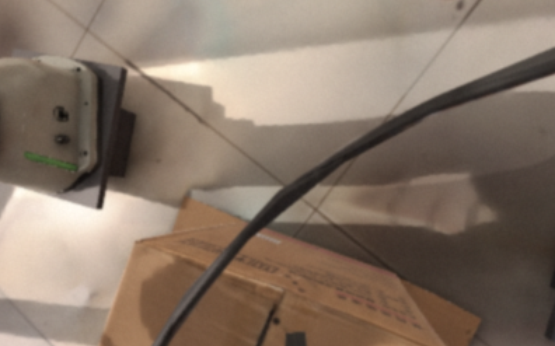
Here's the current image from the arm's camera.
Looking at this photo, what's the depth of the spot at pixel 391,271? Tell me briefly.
Around 43.7 centimeters.
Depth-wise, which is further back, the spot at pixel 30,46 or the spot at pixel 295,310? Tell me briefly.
Probably the spot at pixel 30,46.
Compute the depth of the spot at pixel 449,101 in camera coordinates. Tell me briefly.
Looks like 7.1 centimeters.
